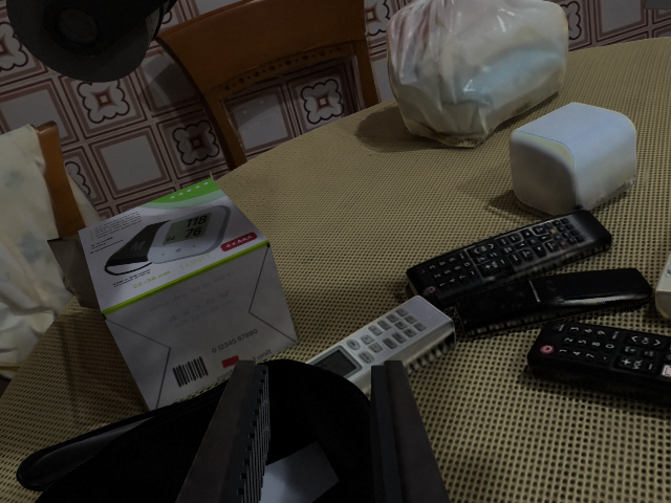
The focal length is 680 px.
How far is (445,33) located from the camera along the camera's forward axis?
761 mm

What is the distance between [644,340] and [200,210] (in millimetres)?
359

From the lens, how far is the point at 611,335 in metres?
0.435

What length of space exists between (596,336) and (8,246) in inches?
23.27

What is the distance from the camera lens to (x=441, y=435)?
43.3cm

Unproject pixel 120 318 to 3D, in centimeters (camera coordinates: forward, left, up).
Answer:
(47.9, 15.1, -4.7)

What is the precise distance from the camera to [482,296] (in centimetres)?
51.4

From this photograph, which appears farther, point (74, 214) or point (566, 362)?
point (74, 214)

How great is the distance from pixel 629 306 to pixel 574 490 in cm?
17.2

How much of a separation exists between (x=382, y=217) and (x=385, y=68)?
0.956 metres

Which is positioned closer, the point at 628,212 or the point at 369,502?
the point at 369,502

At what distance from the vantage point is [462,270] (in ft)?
1.766

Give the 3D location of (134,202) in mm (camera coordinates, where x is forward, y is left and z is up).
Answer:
(1579, 465, 113)

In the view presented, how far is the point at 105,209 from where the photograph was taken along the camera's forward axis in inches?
61.79

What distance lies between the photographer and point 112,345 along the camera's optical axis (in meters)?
0.618

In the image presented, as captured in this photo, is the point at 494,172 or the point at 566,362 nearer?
the point at 566,362

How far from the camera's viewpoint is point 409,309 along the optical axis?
1.683ft
